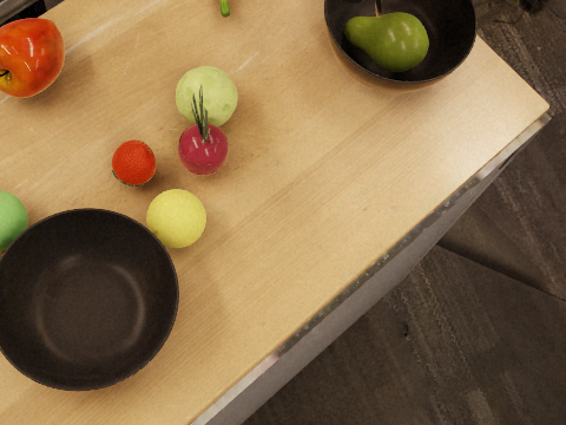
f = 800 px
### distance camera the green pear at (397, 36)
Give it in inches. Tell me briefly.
33.9 inches or so.

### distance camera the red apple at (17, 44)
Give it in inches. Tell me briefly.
31.5 inches or so.

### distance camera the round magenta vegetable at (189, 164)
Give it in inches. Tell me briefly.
32.1 inches or so.

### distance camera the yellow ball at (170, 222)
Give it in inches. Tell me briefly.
30.5 inches or so.

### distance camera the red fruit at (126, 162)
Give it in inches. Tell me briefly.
31.5 inches or so.

